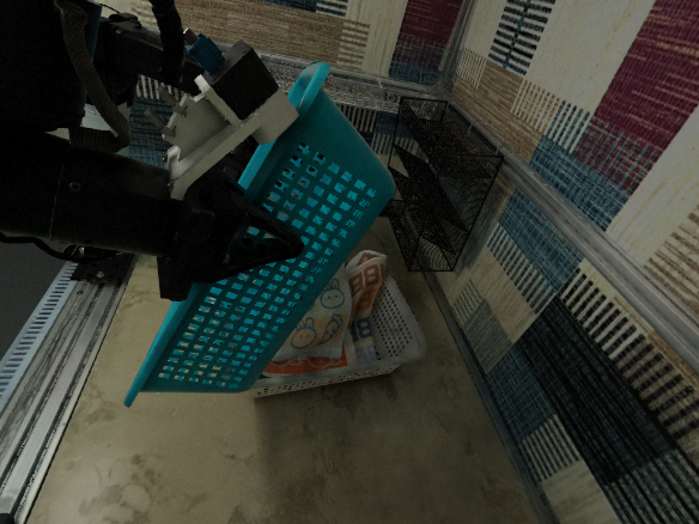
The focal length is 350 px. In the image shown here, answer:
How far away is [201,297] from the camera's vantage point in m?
0.290

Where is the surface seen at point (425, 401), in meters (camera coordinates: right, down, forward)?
(0.145, 0.265, 0.657)

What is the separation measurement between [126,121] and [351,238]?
17.8 centimetres

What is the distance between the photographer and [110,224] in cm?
19.6

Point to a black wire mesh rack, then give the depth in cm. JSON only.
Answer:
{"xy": [449, 215], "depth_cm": 79.0}

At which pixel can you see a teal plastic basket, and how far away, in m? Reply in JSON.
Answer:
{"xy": [344, 200], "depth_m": 0.285}

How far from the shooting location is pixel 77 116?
17.7 cm

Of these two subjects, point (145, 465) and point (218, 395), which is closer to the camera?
point (145, 465)

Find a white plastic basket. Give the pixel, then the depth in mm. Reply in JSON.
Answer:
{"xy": [411, 351], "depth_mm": 643}

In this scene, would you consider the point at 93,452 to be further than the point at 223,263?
Yes

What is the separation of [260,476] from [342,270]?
39.7 centimetres

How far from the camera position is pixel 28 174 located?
172 millimetres

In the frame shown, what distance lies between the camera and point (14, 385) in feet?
1.783

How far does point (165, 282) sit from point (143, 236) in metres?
0.030

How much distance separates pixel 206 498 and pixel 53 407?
11.00 inches

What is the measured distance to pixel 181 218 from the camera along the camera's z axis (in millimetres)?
207

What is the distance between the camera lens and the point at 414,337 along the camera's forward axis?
64.3cm

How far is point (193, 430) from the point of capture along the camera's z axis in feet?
1.779

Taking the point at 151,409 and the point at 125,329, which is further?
the point at 125,329

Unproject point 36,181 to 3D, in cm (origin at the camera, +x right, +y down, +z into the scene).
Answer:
(-15.3, -3.9, 17.4)
